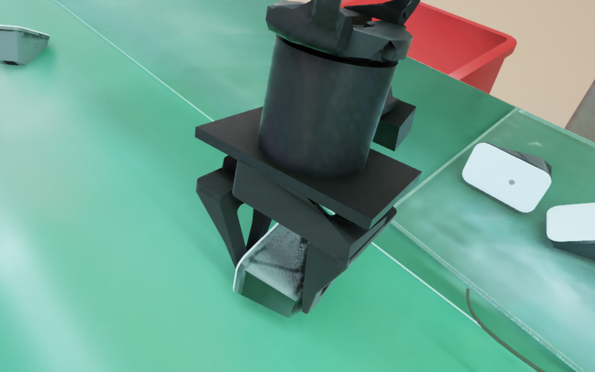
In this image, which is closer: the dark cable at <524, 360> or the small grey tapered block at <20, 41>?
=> The dark cable
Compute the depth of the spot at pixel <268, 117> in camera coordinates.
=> ~8 inches
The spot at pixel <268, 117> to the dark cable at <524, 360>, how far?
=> ~7 inches
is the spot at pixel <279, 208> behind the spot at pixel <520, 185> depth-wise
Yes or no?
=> No
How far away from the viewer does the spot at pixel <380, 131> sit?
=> ~11 inches
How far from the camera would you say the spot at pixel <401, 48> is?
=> ~7 inches
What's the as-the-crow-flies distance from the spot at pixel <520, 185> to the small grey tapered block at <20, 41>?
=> ~23 inches
